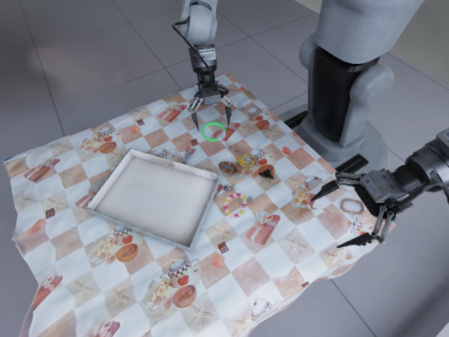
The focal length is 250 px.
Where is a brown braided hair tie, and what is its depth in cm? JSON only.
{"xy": [355, 213], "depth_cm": 68.2}
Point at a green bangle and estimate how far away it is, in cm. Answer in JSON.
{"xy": [218, 138], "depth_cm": 82.4}
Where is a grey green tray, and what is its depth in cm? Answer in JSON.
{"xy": [182, 211], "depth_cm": 68.9}
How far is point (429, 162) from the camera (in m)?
0.395
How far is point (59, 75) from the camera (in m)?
1.875
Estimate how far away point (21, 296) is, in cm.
104.3
